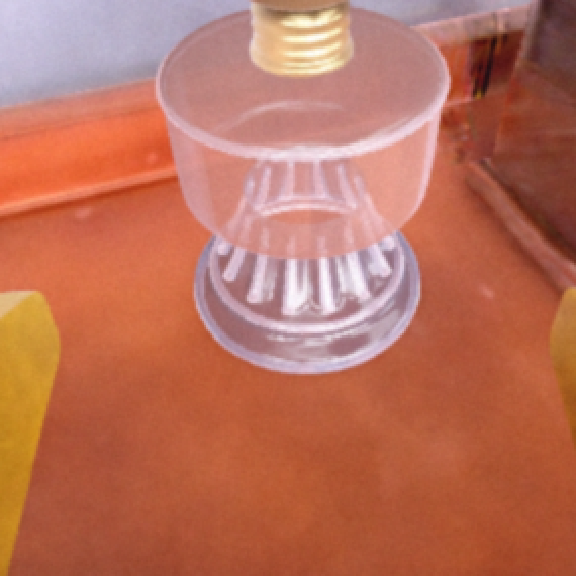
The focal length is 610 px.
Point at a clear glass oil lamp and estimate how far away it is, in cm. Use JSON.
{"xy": [334, 195], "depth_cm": 12.9}
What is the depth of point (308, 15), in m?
0.125
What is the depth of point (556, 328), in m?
0.102
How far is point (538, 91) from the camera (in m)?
0.187
